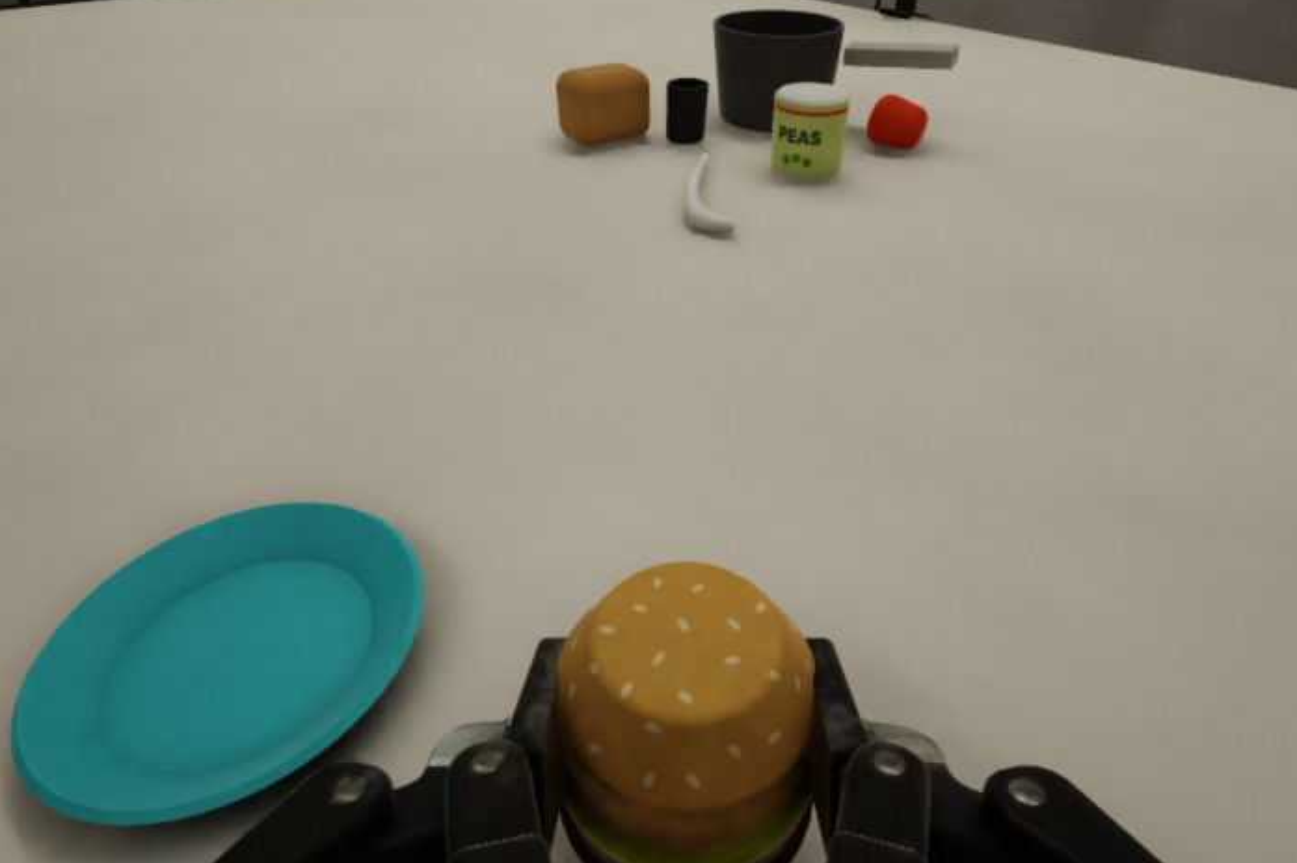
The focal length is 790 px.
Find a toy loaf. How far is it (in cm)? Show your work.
Pixel: (605, 101)
Endpoints: (558, 108), (649, 100)
Size in the image = sqrt((649 - 558)^2 + (108 - 100)^2) = 91 px
Physical size ≈ 6.3 cm
Distance = focal length * physical size / size in the image = 790 * 6.3 / 91 = 54.7 cm
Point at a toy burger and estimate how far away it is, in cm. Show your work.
Pixel: (704, 772)
Endpoints: (558, 729), (814, 729)
Size in the image = 814 - 558 = 256 px
Physical size ≈ 4.5 cm
Distance = focal length * physical size / size in the image = 790 * 4.5 / 256 = 13.9 cm
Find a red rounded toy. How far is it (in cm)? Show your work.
Pixel: (894, 123)
Endpoints: (871, 112), (920, 137)
Size in the image = sqrt((920 - 871)^2 + (137 - 112)^2) = 55 px
Physical size ≈ 3.7 cm
Distance = focal length * physical size / size in the image = 790 * 3.7 / 55 = 53.1 cm
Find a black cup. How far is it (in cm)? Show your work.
Pixel: (691, 108)
Endpoints: (687, 78), (687, 144)
Size in the image = 144 - 78 = 66 px
Physical size ≈ 4.8 cm
Distance = focal length * physical size / size in the image = 790 * 4.8 / 66 = 57.5 cm
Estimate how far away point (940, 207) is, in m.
0.468
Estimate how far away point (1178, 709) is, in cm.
20.2
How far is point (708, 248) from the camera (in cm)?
42.4
